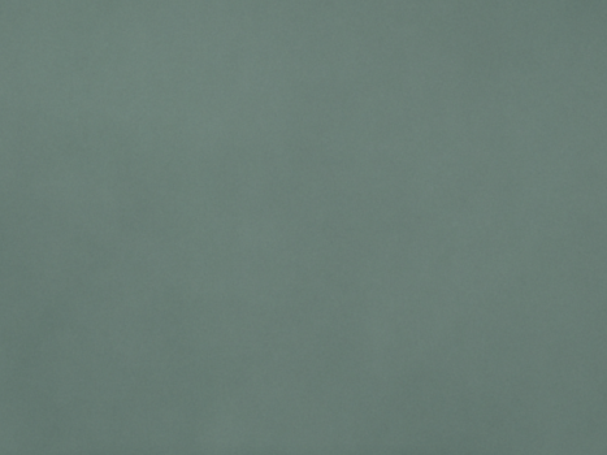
Question: How much distance separates the camera from the point at (x=164, y=207)?
1. 3.4 in 2. 7.7 in 3. 5.1 in
Answer: 1.

Question: Check: the point at (x=313, y=142) nearer than 2 in to camera?
1. Yes 2. No
Answer: 2.

Question: Compute the depth of the point at (x=39, y=25) in camera coordinates.
1. 0.8 in 2. 1.6 in 3. 3.1 in
Answer: 3.

Question: If I'm looking through this camera, how far away is the point at (x=43, y=434)?
1. 6.4 in 2. 3.8 in 3. 10.9 in
Answer: 2.

Question: How much distance separates the camera from the point at (x=225, y=408)?
1. 3.7 in 2. 1.5 in 3. 2.4 in
Answer: 1.

Question: What's the depth of the point at (x=52, y=341) in this frame?
1. 1.7 in 2. 3.6 in
Answer: 2.

Question: What depth does the camera see the point at (x=173, y=316) at?
1. 3.5 in 2. 5.9 in
Answer: 1.

